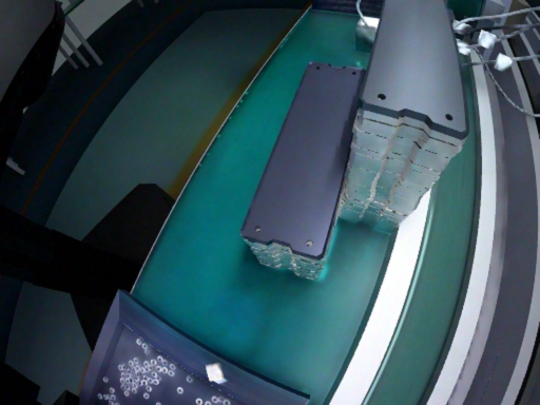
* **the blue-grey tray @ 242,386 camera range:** 0.16 m
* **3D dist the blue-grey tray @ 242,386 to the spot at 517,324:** 0.26 m
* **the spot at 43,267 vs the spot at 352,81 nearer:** The spot at 352,81
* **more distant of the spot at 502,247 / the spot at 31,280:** The spot at 31,280
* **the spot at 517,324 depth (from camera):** 0.14 m
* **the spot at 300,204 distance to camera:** 0.16 m
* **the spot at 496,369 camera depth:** 0.14 m
